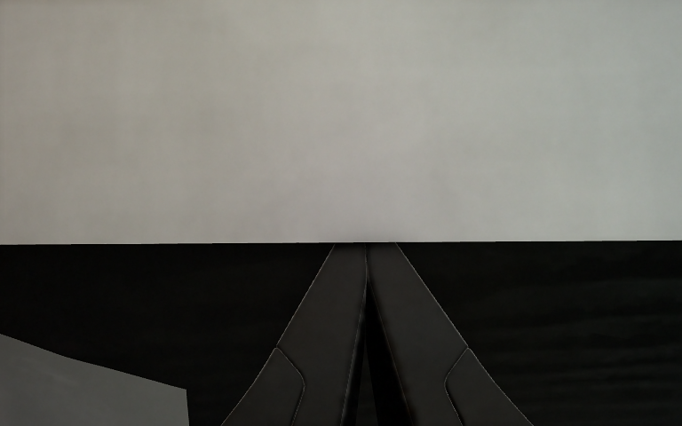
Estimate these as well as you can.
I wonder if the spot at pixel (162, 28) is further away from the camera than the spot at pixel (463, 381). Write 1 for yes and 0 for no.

1

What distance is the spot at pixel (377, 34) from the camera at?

4.7 inches.

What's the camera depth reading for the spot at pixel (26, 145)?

4.6 inches.

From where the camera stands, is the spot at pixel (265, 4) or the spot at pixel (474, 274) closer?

The spot at pixel (265, 4).

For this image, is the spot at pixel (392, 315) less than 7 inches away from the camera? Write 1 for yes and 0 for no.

1

